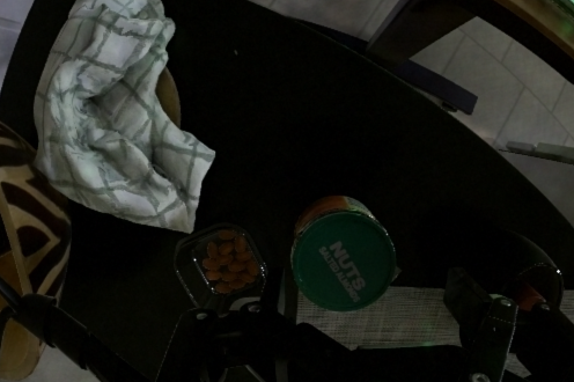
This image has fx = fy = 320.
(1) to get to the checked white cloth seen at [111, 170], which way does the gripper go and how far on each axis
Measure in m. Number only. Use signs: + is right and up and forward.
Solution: [-0.201, 0.051, 0.092]
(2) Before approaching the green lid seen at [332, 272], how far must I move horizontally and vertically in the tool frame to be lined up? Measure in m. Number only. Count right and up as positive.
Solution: [-0.009, -0.038]
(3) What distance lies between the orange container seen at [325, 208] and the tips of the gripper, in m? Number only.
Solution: 0.106
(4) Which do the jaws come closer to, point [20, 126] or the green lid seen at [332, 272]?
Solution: green lid seen at [332, 272]
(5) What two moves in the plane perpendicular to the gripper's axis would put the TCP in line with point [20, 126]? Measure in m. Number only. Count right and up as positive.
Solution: [-0.402, 0.119]
